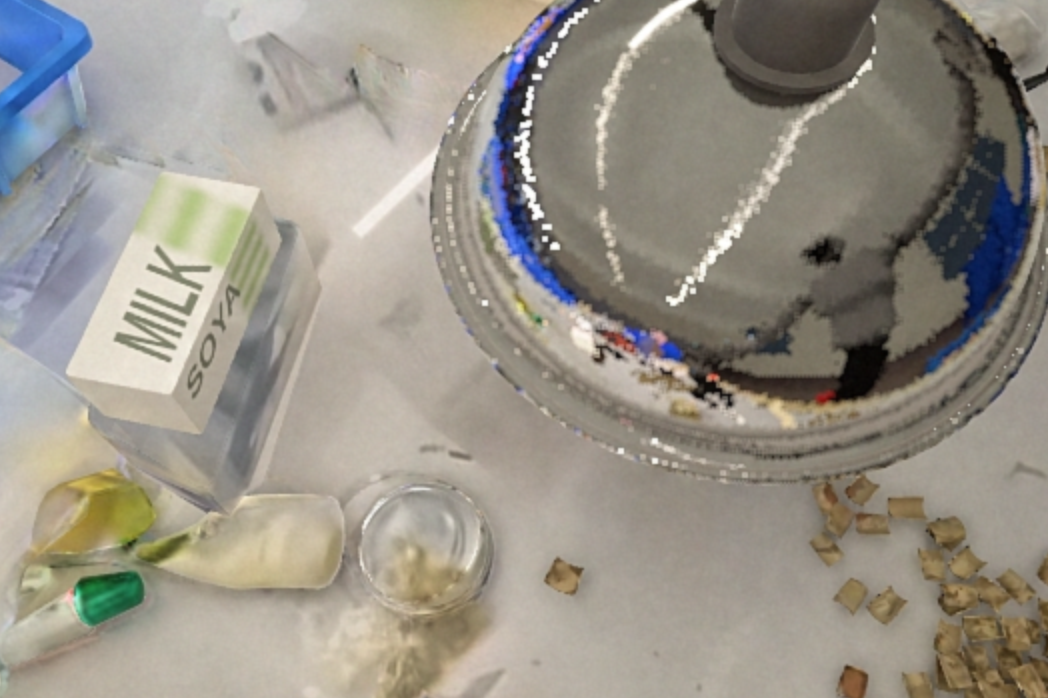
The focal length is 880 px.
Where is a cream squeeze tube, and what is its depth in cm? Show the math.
Location: (309, 553)
Edge pixels: (152, 542), (344, 542)
Apparent size = 344 - 152 = 192 px
Physical size ≈ 10.3 cm
Distance = focal length · physical size / apparent size = 880 · 10.3 / 192 = 47.2 cm
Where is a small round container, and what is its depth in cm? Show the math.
Location: (419, 575)
Edge pixels: (378, 598), (473, 503)
Apparent size = √((473 - 378)² + (598 - 503)²) = 134 px
Physical size ≈ 7.0 cm
Distance = focal length · physical size / apparent size = 880 · 7.0 / 134 = 46.0 cm
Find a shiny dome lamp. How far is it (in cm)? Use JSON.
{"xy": [839, 311], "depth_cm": 28.2}
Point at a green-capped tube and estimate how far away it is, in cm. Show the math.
Location: (27, 645)
Edge pixels: (2, 658), (76, 614)
Apparent size = √((76 - 2)² + (658 - 614)²) = 86 px
Physical size ≈ 4.3 cm
Distance = focal length · physical size / apparent size = 880 · 4.3 / 86 = 44.0 cm
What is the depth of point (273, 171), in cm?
60.4
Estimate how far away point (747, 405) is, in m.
0.304
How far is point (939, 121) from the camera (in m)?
0.284
